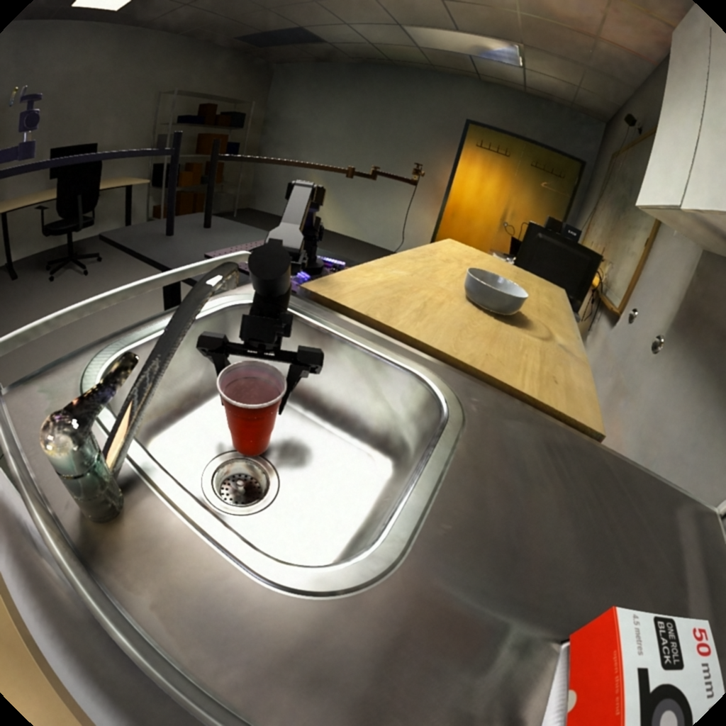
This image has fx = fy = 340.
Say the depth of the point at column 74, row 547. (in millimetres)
about 176 millimeters
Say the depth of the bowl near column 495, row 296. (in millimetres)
about 770 millimeters
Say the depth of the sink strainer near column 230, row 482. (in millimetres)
about 470 millimeters
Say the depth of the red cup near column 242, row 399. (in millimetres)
about 493 millimeters
